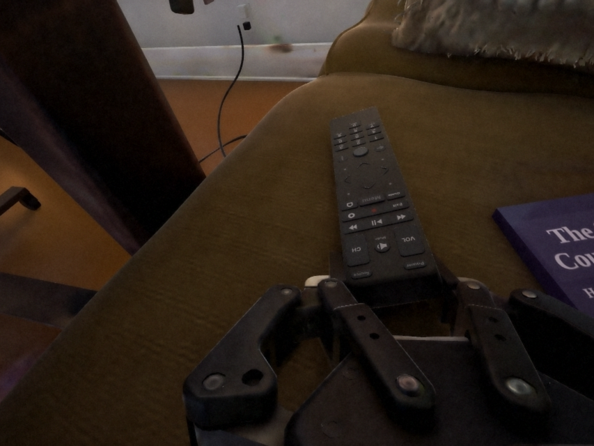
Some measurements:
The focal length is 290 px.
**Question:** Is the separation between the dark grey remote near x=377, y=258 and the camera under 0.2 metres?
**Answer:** Yes.

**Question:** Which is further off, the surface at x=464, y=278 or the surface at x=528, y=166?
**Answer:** surface at x=528, y=166

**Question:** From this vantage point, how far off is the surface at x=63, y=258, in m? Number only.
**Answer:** 0.948

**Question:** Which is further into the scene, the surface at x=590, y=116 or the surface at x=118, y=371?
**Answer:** surface at x=590, y=116

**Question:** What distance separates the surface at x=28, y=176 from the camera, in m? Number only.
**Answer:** 1.334

